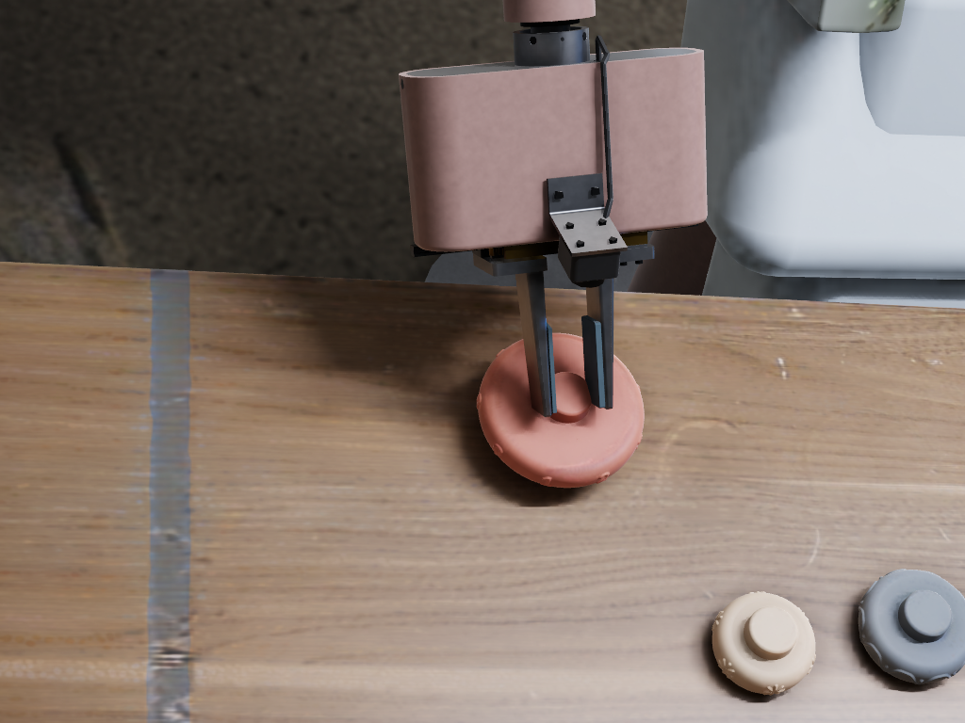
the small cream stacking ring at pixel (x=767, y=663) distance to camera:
113.8 centimeters
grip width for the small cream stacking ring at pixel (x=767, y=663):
5.0 centimeters
